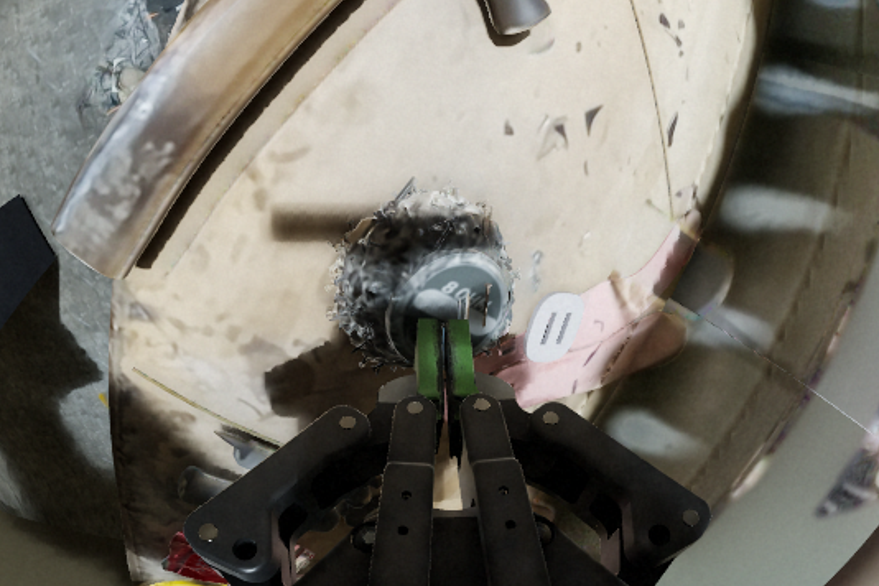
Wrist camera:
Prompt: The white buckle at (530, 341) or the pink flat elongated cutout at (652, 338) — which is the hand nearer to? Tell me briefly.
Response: The nearer one: the white buckle.

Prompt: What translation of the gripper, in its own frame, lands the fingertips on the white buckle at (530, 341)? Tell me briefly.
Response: It's 57 mm right, 54 mm down and 62 mm forward.

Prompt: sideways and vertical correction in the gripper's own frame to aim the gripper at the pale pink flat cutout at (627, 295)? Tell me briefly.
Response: Shift 142 mm right and 53 mm down.

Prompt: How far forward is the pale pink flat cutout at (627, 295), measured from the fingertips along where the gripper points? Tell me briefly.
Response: Approximately 106 mm.

